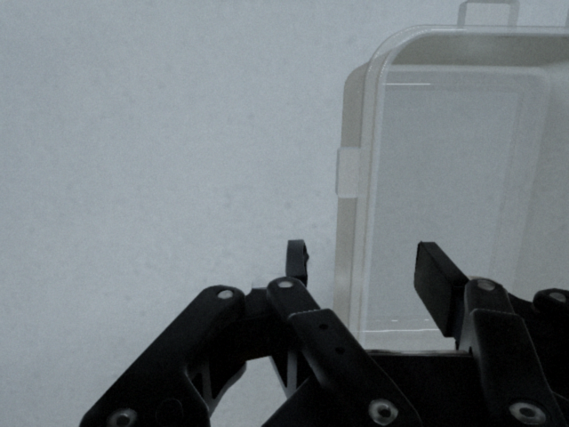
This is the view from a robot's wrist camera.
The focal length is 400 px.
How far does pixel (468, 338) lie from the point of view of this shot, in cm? The depth at pixel (468, 338) is 10.3 centimeters.
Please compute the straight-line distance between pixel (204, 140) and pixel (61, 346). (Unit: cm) As the crow flies, pixel (204, 140) to pixel (61, 346) is 15.7 centimeters.
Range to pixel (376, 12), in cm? Pixel (376, 12) lies at roughly 20.1 centimeters from the camera.
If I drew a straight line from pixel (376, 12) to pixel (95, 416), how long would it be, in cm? The actual distance between pixel (376, 12) and pixel (95, 416) is close to 20.6 centimeters.
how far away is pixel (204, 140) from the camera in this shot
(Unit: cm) Relative to the camera, pixel (204, 140) sits at a depth of 21.4 centimeters.
